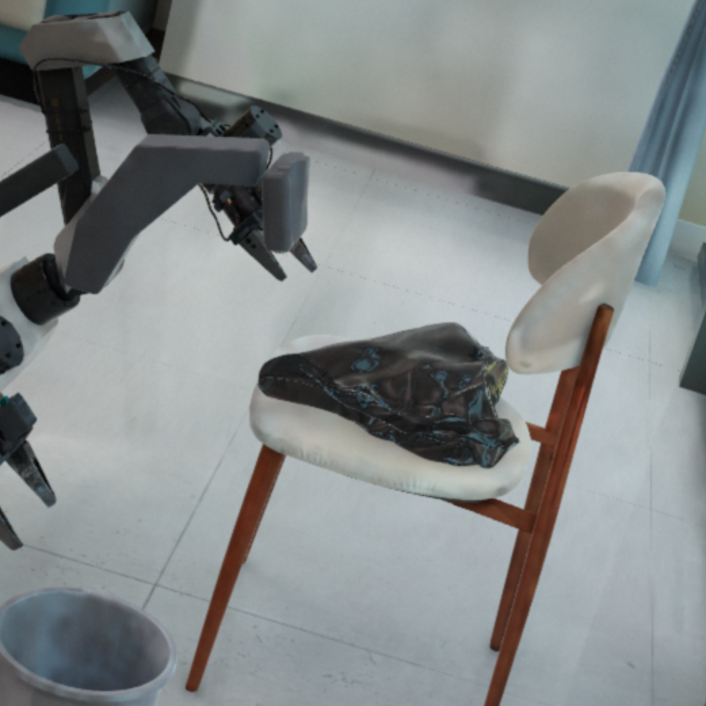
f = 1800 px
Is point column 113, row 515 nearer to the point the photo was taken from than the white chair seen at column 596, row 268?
No.
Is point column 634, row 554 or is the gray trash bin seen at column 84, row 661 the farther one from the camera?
Point column 634, row 554.
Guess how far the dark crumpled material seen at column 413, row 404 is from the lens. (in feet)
8.1 feet.
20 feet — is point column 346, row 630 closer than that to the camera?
Yes.
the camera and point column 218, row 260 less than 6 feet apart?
No.
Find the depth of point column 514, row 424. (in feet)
8.5 feet.
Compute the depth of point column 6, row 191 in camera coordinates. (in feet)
6.7 feet.
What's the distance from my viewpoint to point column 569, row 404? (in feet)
7.7 feet.
